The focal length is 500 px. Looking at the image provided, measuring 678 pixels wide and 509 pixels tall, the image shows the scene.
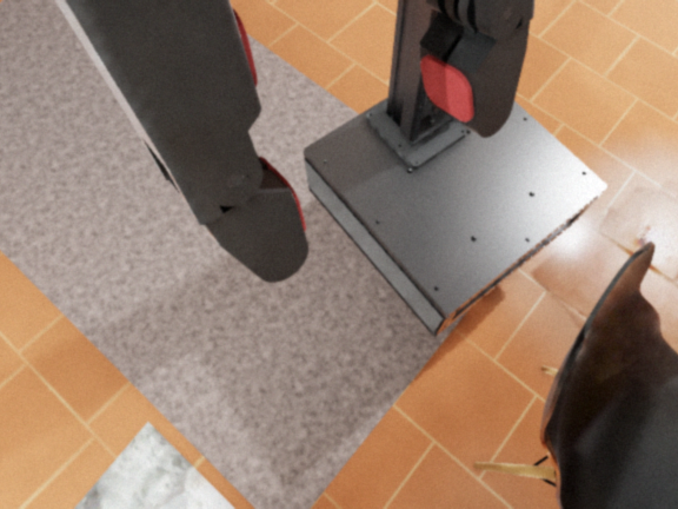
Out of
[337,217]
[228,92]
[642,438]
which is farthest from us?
[337,217]

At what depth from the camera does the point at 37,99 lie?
176.8cm

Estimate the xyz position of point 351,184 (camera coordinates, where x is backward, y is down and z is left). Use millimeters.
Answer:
(-1145, -161, -29)

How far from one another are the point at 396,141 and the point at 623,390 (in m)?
0.71

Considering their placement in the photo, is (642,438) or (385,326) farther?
(385,326)

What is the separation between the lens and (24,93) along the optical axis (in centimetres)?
177.9

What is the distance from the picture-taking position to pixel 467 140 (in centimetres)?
118.8

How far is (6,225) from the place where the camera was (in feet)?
5.18

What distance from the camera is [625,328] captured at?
0.88 meters

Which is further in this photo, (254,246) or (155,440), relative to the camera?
(155,440)

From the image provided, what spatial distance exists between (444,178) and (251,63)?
1034mm

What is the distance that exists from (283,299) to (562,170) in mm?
831

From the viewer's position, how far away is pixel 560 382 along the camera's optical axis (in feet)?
2.03

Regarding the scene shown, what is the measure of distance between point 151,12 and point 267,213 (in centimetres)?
8.4

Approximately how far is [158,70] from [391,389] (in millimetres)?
1304

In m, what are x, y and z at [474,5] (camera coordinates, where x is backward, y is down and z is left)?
(-0.203, -0.103, -0.056)

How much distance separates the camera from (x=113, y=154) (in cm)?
167.5

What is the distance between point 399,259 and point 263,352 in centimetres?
54.8

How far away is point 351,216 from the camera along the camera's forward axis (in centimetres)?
116.3

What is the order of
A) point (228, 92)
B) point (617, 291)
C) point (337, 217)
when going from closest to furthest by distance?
point (228, 92) < point (617, 291) < point (337, 217)

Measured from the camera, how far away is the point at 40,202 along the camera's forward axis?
5.284 feet

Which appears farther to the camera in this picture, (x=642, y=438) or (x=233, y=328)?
(x=233, y=328)

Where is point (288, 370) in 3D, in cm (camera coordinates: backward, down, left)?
(-138.7, 31.9, 13.6)
